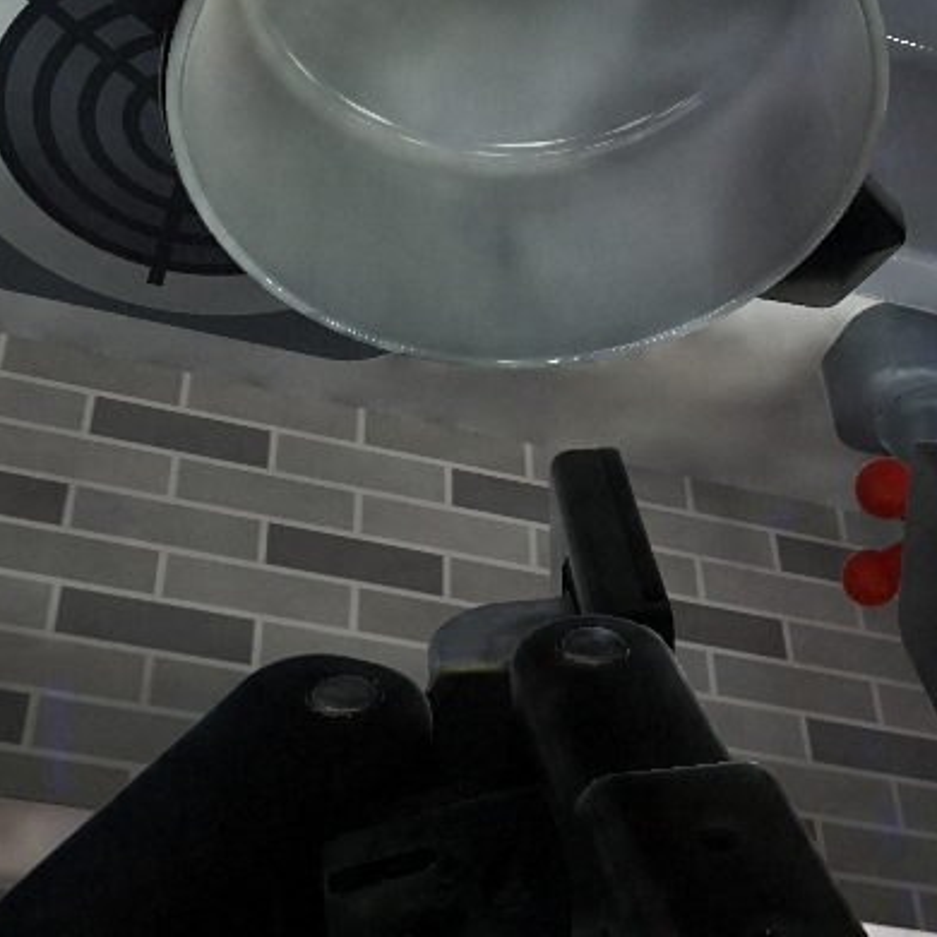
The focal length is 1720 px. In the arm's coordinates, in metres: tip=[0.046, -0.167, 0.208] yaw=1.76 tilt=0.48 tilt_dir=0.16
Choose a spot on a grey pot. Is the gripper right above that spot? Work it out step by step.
Grey pot: at (395, 37)
Spot straight below the gripper: above the image
Error right in the image ~ -0.042 m
Error up in the image ~ -0.079 m
Image right, in the arm's axes = (cos(yaw), sin(yaw)) = (cos(1.76), sin(1.76)) = (-0.188, 0.982)
Image up, in the arm's axes = (-sin(yaw), cos(yaw)) = (-0.982, -0.188)
Move = error right * image right + error up * image up = -0.042 * (-0.188, 0.982) + (-0.079) * (-0.982, -0.188) = (0.085, -0.026) m
Goal = tip + move = (0.046, -0.167) + (0.085, -0.026) = (0.131, -0.193) m
Length of the move = sqrt(0.085**2 + (-0.026)**2) = 0.089 m
Lined up (within 0.02 m)? 0.089 >= 0.02, so no
